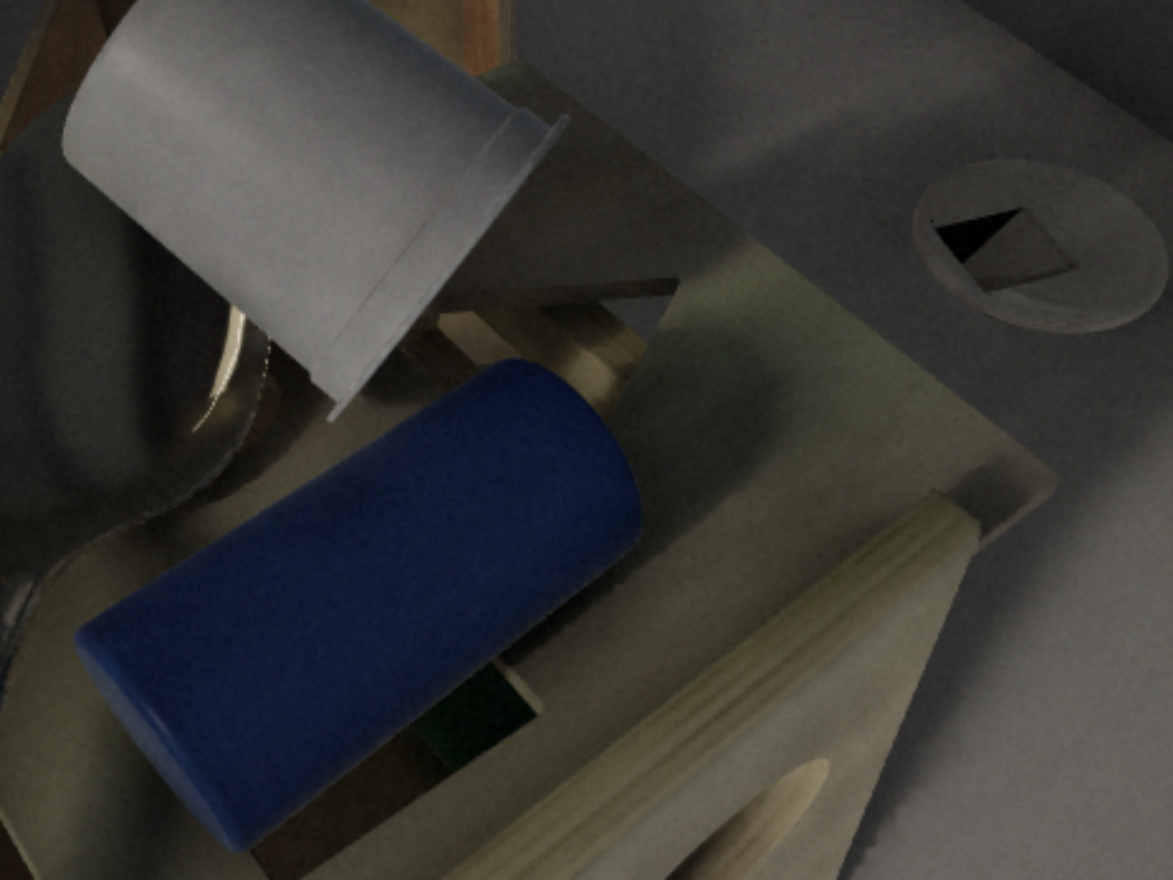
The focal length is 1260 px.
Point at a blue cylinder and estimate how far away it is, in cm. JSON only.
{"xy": [524, 466], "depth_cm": 13.9}
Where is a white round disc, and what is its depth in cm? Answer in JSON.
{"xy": [1025, 228], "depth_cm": 41.7}
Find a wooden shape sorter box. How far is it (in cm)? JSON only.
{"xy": [797, 721], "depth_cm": 15.0}
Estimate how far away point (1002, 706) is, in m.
0.302
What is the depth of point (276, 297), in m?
0.149
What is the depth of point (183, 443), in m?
0.170
